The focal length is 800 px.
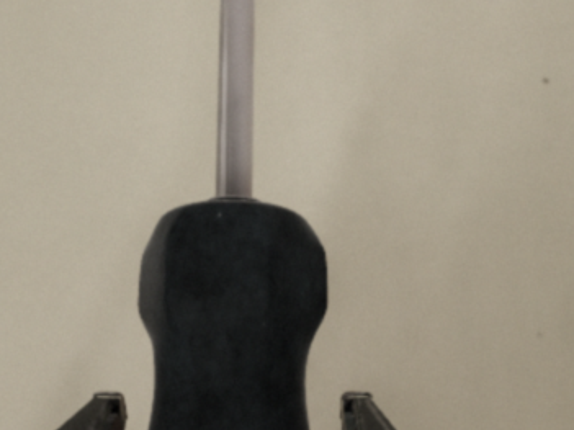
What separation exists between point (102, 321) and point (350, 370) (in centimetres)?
5.4

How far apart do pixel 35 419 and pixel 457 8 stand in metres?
0.13

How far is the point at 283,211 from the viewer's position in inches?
3.86

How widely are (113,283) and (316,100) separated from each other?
0.06 metres

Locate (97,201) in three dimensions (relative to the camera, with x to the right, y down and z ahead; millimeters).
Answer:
(-42, -3, 177)

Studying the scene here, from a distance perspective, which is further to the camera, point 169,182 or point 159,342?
point 169,182

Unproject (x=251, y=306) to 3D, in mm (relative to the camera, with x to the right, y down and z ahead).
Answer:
(-4, 10, 92)

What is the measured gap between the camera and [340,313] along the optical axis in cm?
17.1

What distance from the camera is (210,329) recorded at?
92 millimetres

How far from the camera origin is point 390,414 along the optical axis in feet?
0.55

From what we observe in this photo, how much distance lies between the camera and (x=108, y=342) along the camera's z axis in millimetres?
171

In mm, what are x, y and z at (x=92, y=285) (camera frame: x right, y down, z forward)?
(-42, 15, 174)

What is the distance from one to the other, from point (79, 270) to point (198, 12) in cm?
6.5

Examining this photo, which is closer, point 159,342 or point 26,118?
point 159,342

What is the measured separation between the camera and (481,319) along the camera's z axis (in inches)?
6.67

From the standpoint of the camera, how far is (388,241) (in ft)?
0.57

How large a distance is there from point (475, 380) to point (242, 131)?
8.9 cm

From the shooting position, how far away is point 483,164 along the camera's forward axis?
17.6cm

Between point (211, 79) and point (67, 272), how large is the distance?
0.05m

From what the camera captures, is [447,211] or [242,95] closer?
[242,95]

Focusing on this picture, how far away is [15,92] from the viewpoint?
0.18 m
